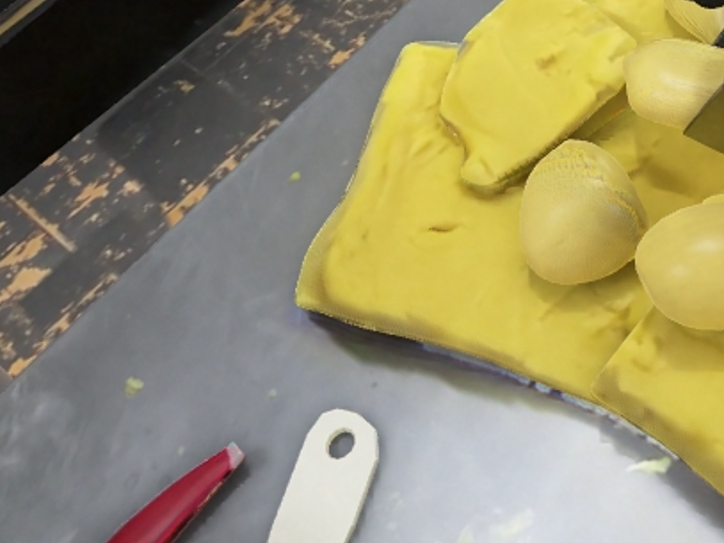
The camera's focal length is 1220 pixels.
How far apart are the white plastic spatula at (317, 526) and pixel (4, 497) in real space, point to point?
Approximately 16.6 centimeters.
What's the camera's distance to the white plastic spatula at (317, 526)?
Approximately 57.8 centimeters.
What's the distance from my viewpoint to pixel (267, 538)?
Approximately 58.7 centimeters.
